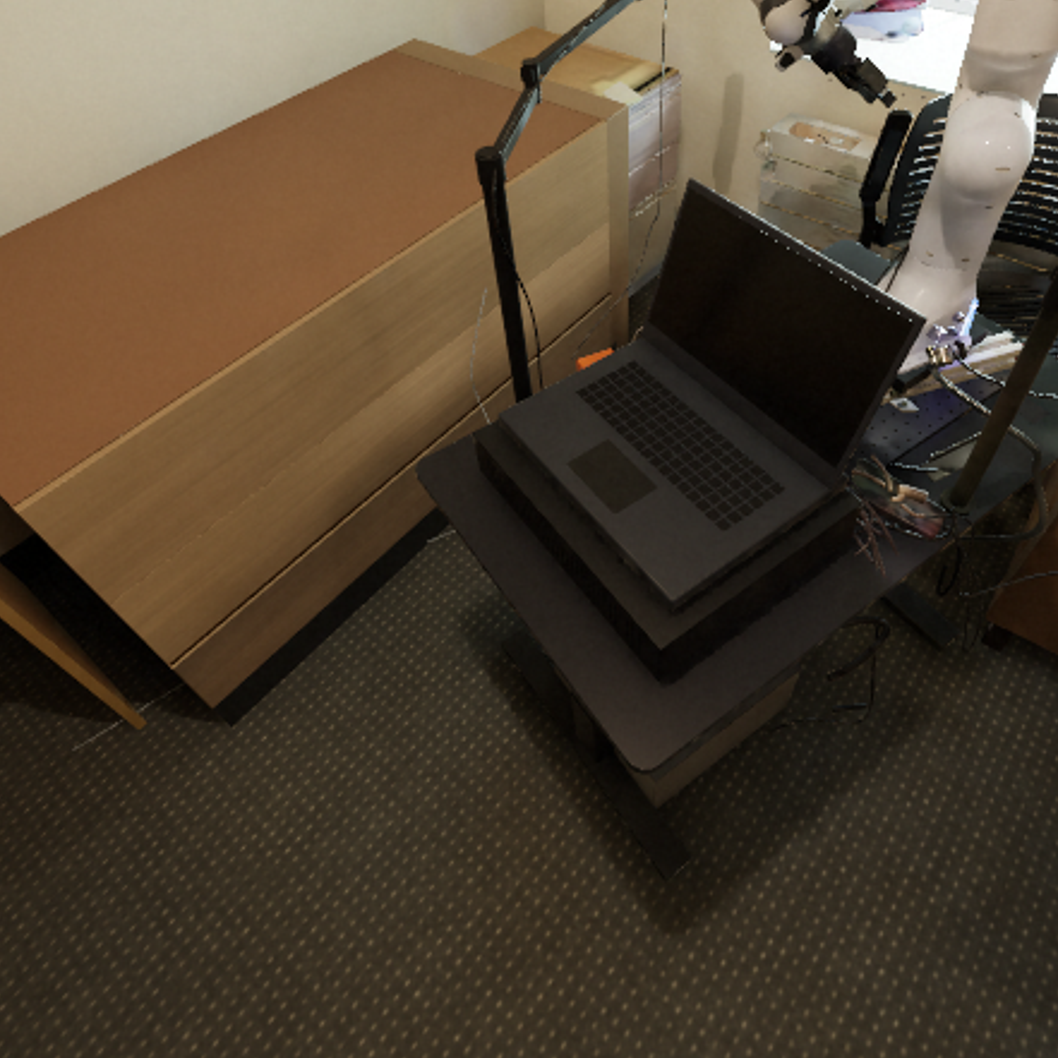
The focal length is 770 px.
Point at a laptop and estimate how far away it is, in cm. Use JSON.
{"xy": [761, 327], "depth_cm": 103.7}
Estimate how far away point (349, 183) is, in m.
1.69
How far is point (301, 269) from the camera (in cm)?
148.1
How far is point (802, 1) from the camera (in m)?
1.18
